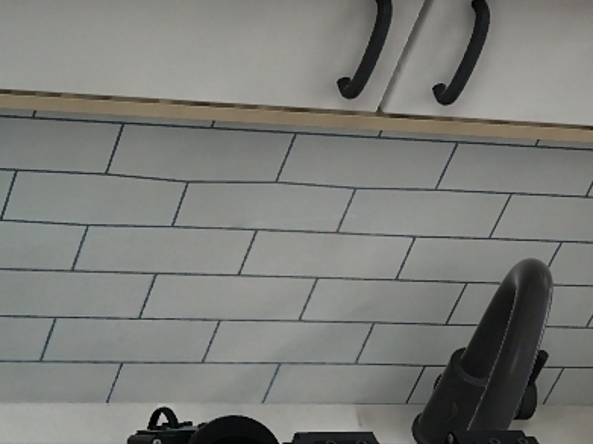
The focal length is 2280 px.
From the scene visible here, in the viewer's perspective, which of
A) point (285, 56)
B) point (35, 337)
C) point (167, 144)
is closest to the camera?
point (285, 56)

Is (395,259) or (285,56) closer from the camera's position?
(285,56)

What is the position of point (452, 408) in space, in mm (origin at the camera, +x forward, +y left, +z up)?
(1388, -95, -114)

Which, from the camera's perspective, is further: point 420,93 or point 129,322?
point 129,322

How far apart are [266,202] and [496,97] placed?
16.8 centimetres

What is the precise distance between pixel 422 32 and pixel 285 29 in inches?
2.83

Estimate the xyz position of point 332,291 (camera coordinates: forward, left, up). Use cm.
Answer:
(134.3, -2.1, -4.1)

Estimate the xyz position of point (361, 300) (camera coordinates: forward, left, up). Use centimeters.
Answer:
(135.6, -3.9, -4.7)

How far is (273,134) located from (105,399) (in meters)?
0.221

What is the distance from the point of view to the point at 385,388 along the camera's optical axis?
142.4 cm

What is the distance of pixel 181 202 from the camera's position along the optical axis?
125.5 cm

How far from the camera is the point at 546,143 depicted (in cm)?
129.9

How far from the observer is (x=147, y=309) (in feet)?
4.305

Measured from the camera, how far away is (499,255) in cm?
136.0

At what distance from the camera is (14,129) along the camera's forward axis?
3.885 feet

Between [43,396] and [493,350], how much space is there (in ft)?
0.882

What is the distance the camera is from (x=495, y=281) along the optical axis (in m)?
1.376

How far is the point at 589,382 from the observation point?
1.475m

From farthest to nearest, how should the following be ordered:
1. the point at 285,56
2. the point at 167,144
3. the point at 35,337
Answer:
the point at 35,337 > the point at 167,144 > the point at 285,56

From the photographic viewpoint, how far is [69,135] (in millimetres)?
1197

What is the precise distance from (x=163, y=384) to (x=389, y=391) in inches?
5.97

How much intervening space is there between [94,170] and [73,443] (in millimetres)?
193
